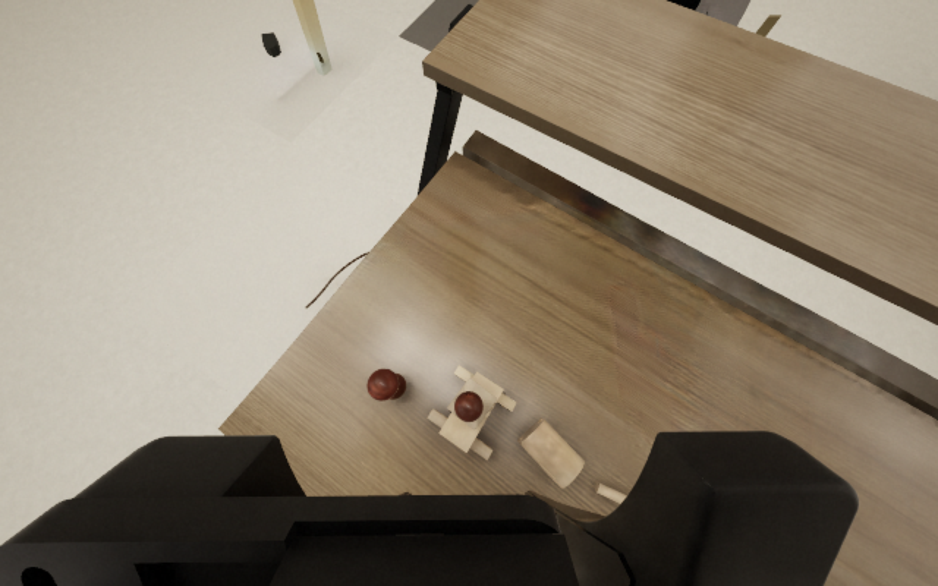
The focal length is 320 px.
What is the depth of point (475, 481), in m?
0.299
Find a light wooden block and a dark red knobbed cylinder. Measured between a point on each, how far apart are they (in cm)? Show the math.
Light wooden block: at (547, 444), depth ≈ 28.0 cm
Dark red knobbed cylinder: at (383, 380), depth ≈ 27.0 cm
Gap in the image plane ≈ 15.4 cm
Depth gap = 28.0 - 27.0 = 1.0 cm
Distance = √(gap in the image plane² + depth gap²) = √(15.4² + 1.0²) = 15.4 cm
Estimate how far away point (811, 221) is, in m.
0.233
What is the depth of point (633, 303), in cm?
35.3
